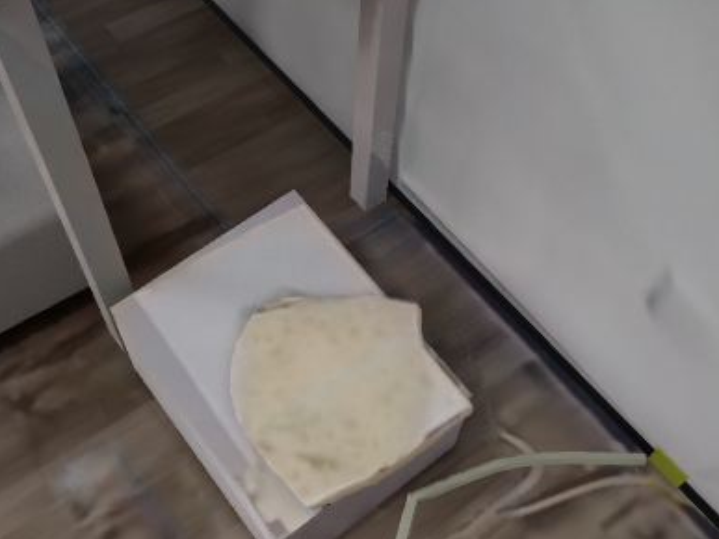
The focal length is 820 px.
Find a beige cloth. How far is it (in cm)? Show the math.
Location: (333, 407)
Edge pixels: (244, 431), (423, 336)
Apparent size = √((423 − 244)² + (431 − 336)²) = 203 px
Actual size ≈ 28.3 cm
Depth = focal length × actual size ÷ apparent size = 820 × 28.3 ÷ 203 = 114.3 cm
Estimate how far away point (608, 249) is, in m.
1.166
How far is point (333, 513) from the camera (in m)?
1.143
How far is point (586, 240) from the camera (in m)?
1.196
